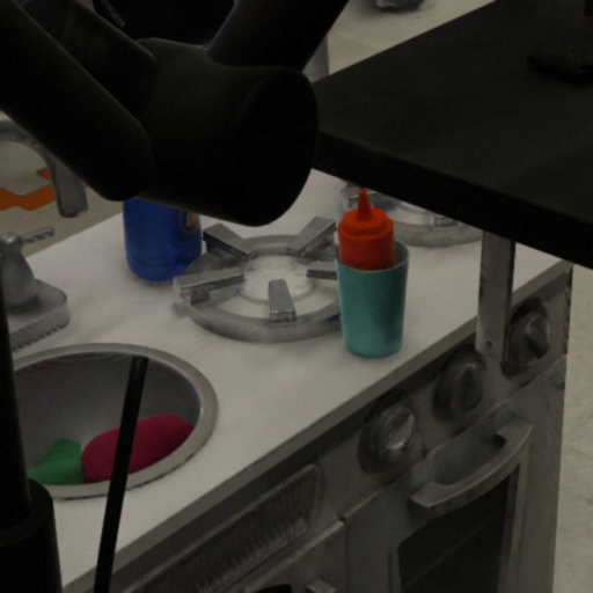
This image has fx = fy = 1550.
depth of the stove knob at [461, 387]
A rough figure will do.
104 cm
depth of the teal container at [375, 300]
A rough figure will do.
96 cm
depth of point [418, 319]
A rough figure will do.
103 cm
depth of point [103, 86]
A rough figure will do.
37 cm
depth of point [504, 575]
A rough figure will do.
120 cm
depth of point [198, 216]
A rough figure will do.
109 cm
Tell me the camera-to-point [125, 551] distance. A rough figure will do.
84 cm
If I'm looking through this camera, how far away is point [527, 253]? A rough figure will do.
110 cm
